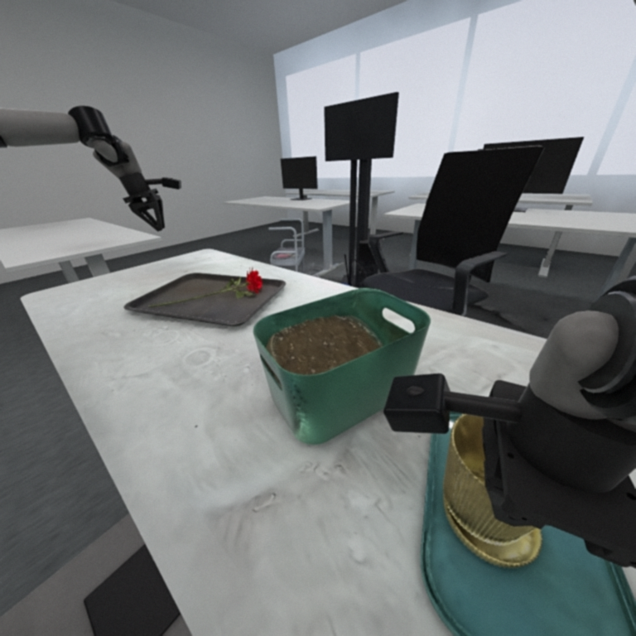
> which of the red flower at <254, 283> and the office chair at <474, 229> does the camera see from farther away
the office chair
> I'm trying to figure out if the green soil box at <349, 394> or the spot at pixel <269, 327> is closer to the camera. Which?
the green soil box at <349, 394>
> At what distance from the camera does the spot at pixel <310, 277> appear?
965 mm
> What's the camera depth reading for the spot at pixel <508, 366>?
515 mm
